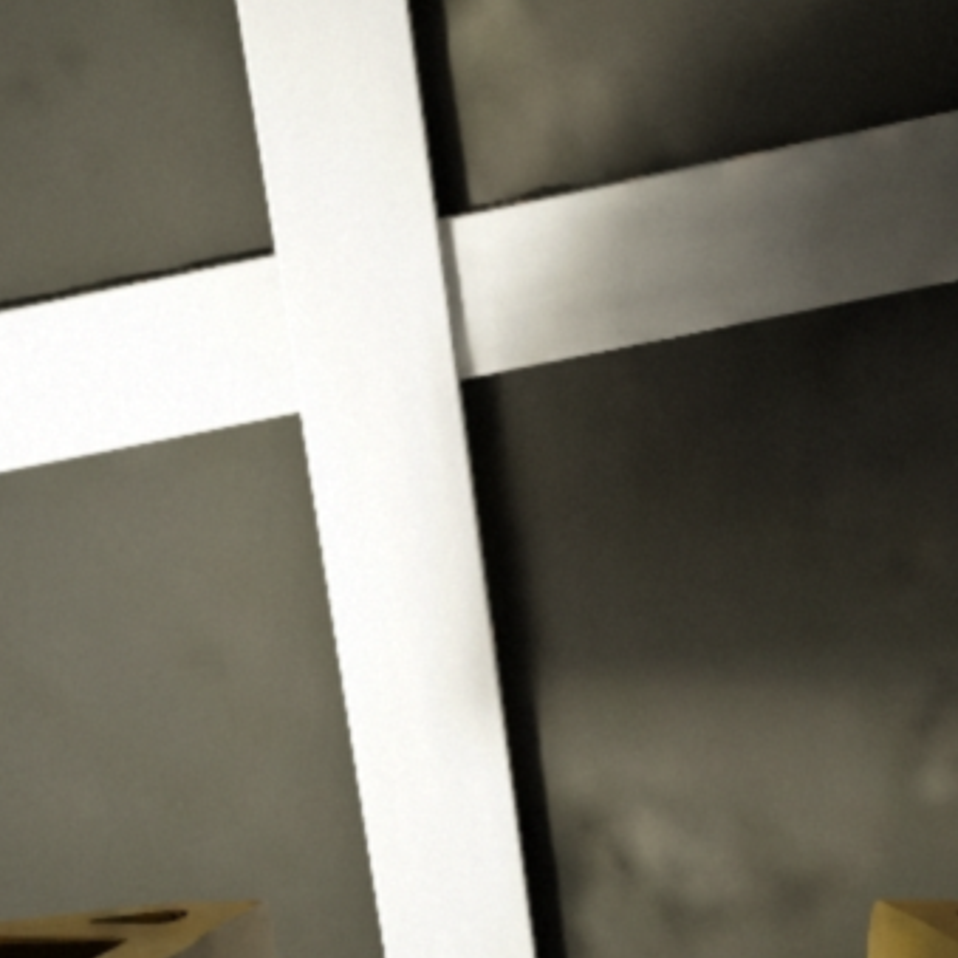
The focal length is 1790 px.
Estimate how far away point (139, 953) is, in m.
0.10
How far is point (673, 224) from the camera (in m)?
0.15
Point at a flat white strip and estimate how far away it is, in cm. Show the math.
Location: (371, 122)
Endpoints: (308, 463), (468, 438)
Span in the image = √((468 - 308)² + (463 - 438)²) = 162 px
Real span ≈ 1.4 cm
Distance from the camera = focal length · real span / span in the image = 1790 · 1.4 / 162 = 15.5 cm
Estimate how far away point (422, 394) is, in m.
0.15
